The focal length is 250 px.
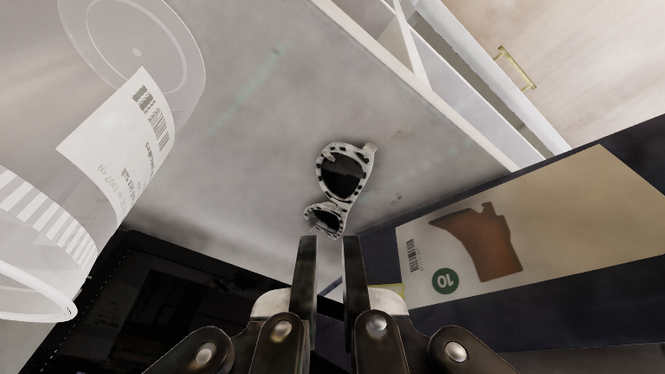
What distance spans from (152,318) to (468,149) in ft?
1.006

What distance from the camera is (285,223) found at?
0.920 ft

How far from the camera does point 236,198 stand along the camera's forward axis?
0.838ft

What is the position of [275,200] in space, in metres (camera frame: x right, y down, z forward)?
(-0.057, 0.013, 0.251)

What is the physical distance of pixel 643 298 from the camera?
4.56 inches

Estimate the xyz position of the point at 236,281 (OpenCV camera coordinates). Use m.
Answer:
(-0.109, 0.108, 0.284)

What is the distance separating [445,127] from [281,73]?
115mm

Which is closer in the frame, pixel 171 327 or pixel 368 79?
pixel 368 79

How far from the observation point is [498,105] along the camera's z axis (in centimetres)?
64.1

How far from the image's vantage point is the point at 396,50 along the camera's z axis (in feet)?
0.780

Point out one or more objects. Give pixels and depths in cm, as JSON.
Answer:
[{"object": "sunglasses", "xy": [337, 163], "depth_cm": 19.4}]

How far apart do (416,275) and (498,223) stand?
0.228 feet

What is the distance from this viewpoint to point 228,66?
157mm

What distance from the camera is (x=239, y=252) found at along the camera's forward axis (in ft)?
1.124

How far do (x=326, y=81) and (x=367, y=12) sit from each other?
7.96 inches

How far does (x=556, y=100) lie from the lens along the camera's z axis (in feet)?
2.478

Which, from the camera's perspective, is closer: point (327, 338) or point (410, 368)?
point (410, 368)

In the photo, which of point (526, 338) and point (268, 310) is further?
point (526, 338)
